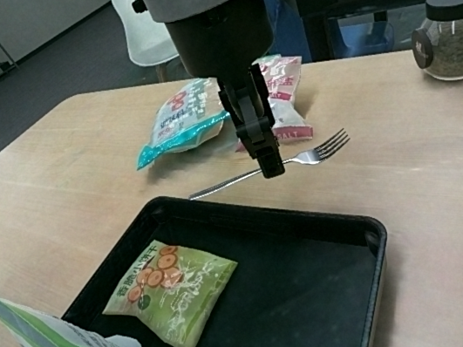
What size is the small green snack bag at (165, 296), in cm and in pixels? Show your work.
Real size ≈ 8.3 cm
Opposite edges: (150, 328), (190, 248)
Size in pixels = √((190 - 150)² + (328 - 248)²) = 89 px
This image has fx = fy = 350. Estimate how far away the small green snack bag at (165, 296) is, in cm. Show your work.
Distance from the camera = focal length × real size / size in pixels = 350 × 8.3 / 89 = 32.6 cm
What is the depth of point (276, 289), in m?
0.322
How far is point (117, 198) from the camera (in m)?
0.542
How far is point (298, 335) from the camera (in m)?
0.284
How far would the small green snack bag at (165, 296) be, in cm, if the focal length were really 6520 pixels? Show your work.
Distance from the camera = focal length × real size / size in pixels = 6520 × 8.3 / 89 = 608.0 cm
